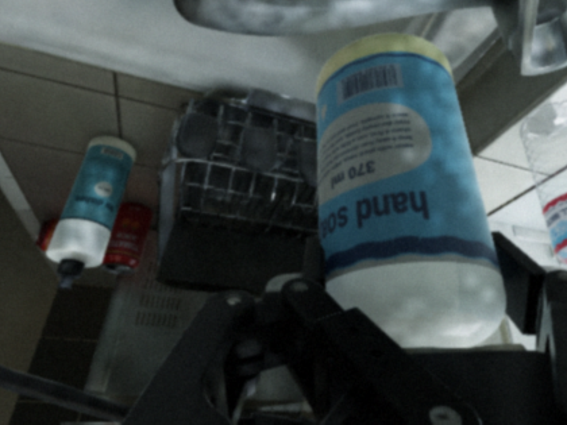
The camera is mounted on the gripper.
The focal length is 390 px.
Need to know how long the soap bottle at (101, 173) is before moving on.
176 millimetres
